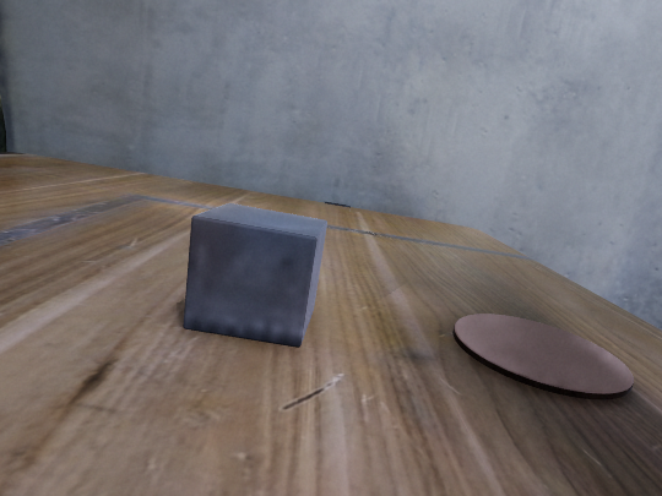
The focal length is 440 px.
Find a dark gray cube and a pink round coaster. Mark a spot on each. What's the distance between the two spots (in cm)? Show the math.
Dark gray cube: pixel (254, 248), depth: about 19.5 cm
Pink round coaster: pixel (586, 368), depth: about 23.7 cm
Offset across the image: about 17.7 cm
Depth offset = 23.7 - 19.5 = 4.2 cm
Straight-line distance = sqrt(offset across the image^2 + depth offset^2) = sqrt(17.7^2 + 4.2^2) = 18.2 cm
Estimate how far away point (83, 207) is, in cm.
40.4
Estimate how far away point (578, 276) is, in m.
0.836
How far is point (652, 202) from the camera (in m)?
0.813
